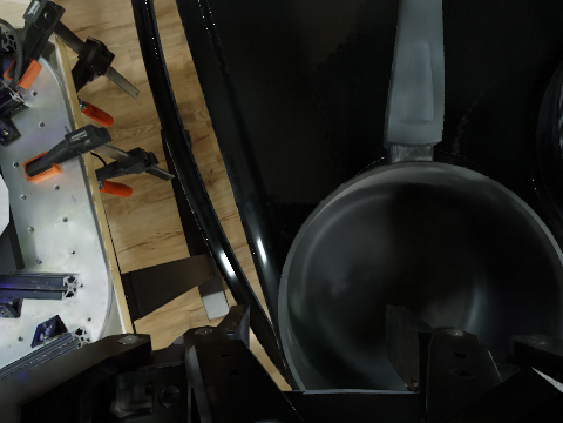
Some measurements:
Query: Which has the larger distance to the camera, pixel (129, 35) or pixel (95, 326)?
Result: Pixel (129, 35).
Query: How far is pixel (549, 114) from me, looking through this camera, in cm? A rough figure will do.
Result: 25 centimetres.
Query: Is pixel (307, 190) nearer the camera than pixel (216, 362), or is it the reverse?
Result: Pixel (216, 362).
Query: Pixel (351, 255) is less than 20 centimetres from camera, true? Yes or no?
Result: No.
